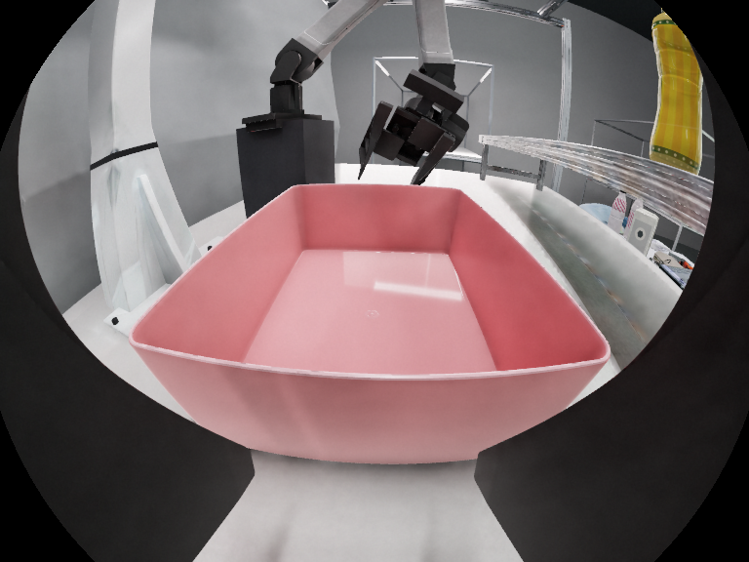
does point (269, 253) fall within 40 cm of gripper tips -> yes
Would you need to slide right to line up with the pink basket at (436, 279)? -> yes
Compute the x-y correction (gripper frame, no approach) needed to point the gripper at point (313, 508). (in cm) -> 3.2 cm to the left and 7.2 cm down
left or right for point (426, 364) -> right
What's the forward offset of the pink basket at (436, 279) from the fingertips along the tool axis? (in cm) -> approximately 26.5 cm
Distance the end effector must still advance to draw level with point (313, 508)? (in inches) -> approximately 1.9 in
